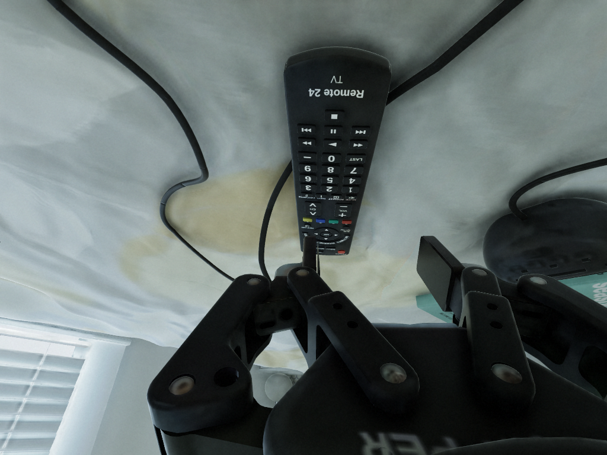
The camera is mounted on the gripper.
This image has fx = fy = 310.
the black remote control at (337, 84) distance to camera (inches) = 5.7
sensor-to-black cord at (98, 38) distance (inches) = 5.5
lens-to-spot at (157, 166) distance (inches) = 9.7
the spot at (462, 85) camera depth (inches) = 6.2
the black cord at (98, 38) to the black remote control at (337, 84) dist (inches) = 4.3
depth to the spot at (5, 179) (inches) = 10.4
the spot at (594, 99)/the spot at (157, 389) farther from lens = spot at (594, 99)
